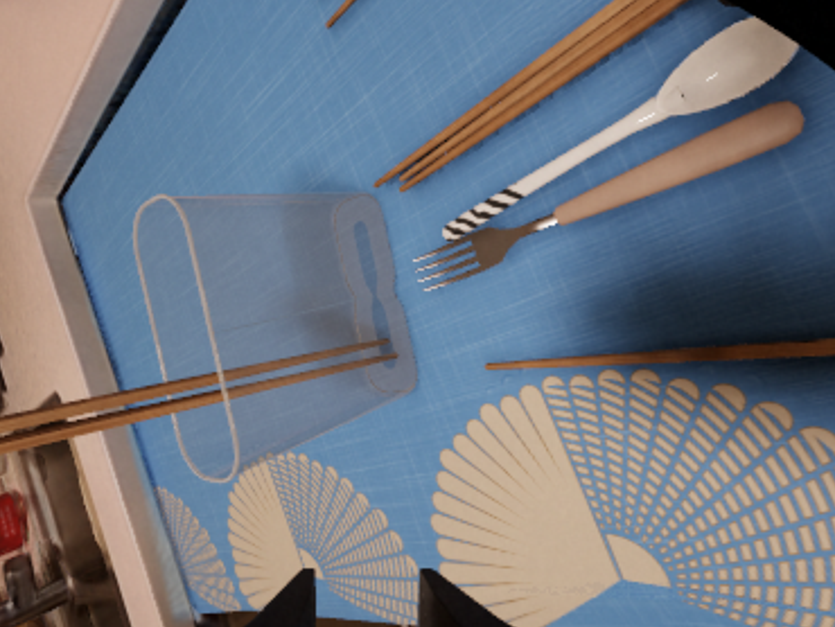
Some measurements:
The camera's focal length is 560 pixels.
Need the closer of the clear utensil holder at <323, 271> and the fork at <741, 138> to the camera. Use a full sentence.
Between the clear utensil holder at <323, 271> and the fork at <741, 138>, the one closer to the camera is the fork.
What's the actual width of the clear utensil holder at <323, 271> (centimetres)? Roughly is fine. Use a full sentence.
Measured across, the clear utensil holder at <323, 271> comes to 15 centimetres.
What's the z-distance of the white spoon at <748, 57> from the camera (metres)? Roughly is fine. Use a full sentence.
Seen from the camera, the white spoon at <748, 57> lies at a depth of 0.22 metres.
